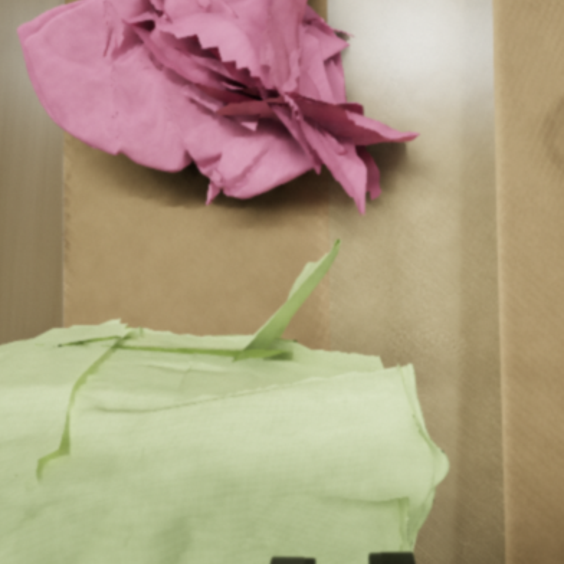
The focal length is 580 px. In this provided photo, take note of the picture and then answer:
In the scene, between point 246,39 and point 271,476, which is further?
point 246,39

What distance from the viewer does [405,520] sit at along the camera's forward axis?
0.385ft

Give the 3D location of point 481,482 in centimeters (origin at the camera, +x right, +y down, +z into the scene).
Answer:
(10.0, 9.9, 28.9)

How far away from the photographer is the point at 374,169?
276mm

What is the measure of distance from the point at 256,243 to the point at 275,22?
11.0cm

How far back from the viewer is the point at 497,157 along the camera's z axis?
27.9 centimetres

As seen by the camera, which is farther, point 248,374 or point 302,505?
point 248,374

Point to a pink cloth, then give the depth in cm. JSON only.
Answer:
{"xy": [166, 95], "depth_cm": 25.4}

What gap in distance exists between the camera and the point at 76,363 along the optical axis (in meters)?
0.16

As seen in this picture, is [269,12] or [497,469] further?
[497,469]

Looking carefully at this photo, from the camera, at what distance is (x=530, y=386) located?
0.28 meters

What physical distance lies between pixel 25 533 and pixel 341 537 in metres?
0.06

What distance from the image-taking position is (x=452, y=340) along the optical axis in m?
0.29

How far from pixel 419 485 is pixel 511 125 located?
21.6 cm

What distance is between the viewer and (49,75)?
0.25m

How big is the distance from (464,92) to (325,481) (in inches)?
8.87

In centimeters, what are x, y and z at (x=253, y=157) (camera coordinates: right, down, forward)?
(-1.2, -5.7, 26.3)

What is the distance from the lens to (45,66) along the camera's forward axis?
24.9 centimetres
